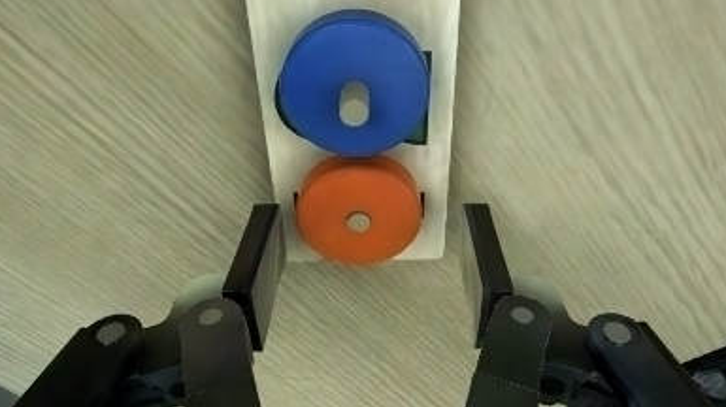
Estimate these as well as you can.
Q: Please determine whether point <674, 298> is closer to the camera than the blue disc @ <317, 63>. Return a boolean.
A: false
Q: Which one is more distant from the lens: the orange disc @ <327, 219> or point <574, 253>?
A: point <574, 253>
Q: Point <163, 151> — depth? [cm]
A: 17 cm
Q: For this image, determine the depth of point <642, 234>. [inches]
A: 7 in
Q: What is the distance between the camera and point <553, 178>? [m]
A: 0.18 m
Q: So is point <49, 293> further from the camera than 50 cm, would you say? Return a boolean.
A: false
